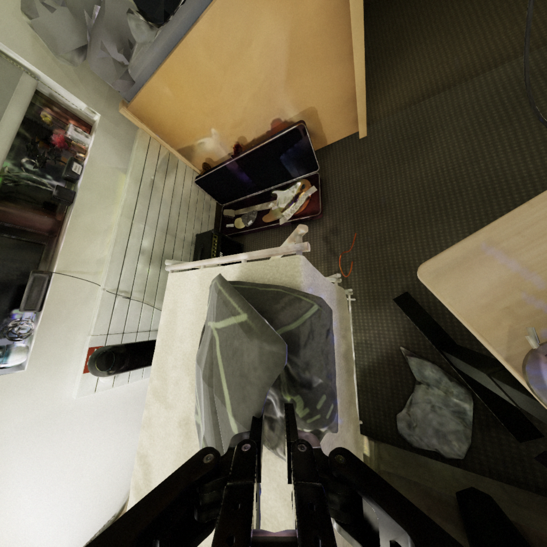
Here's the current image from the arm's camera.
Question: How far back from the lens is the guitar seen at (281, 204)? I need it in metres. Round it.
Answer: ~1.47 metres.

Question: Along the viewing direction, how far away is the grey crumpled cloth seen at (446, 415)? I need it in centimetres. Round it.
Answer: ~82 centimetres.

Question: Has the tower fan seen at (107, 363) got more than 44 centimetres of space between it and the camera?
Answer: Yes.

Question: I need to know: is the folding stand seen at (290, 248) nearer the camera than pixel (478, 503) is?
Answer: Yes.

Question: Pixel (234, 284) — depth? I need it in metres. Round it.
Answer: ~0.29 metres.

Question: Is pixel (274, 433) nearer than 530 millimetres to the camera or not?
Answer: Yes.

